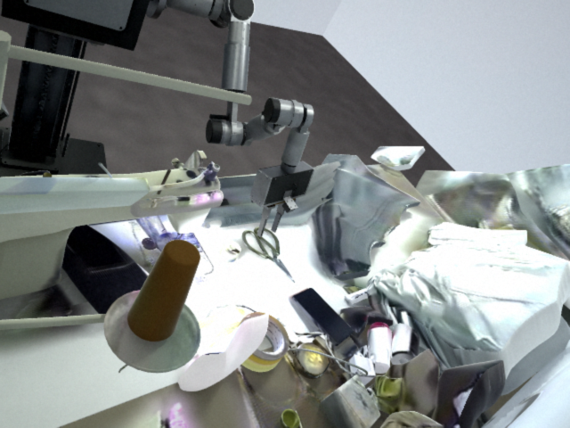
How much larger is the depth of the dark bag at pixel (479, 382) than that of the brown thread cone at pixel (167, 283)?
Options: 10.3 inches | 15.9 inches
15.9 inches
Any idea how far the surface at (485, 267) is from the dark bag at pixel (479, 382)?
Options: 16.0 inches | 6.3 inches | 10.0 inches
16.0 inches
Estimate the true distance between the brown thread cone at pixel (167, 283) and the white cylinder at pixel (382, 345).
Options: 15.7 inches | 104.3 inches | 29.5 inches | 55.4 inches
29.5 inches
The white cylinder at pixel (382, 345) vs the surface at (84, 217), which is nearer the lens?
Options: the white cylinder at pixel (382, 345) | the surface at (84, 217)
the surface at (84, 217)
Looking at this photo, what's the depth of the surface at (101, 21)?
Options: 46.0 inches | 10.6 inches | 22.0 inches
46.0 inches
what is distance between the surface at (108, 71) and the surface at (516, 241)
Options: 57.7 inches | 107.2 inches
57.7 inches
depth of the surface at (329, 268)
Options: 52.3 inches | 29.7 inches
52.3 inches
